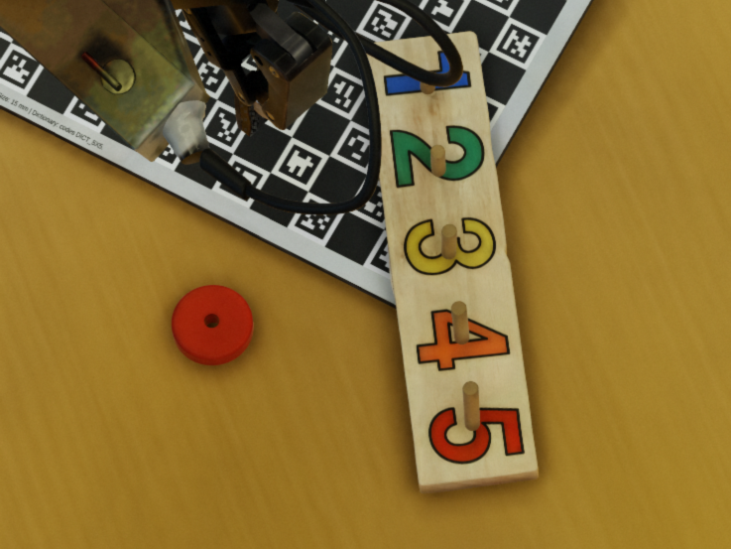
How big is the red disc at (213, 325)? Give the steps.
True size ≈ 3.7 cm
Edges: (171, 325), (253, 325)
Size in pixels = 253 − 171 = 82 px
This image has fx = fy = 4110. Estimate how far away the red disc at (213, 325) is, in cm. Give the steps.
Depth = focal length × true size ÷ size in pixels = 4110 × 3.7 ÷ 82 = 185.5 cm
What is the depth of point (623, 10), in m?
1.941
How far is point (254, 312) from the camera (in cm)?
187.8
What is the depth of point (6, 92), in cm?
191.4
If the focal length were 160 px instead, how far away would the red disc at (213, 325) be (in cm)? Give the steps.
Depth = focal length × true size ÷ size in pixels = 160 × 3.7 ÷ 82 = 7.2 cm
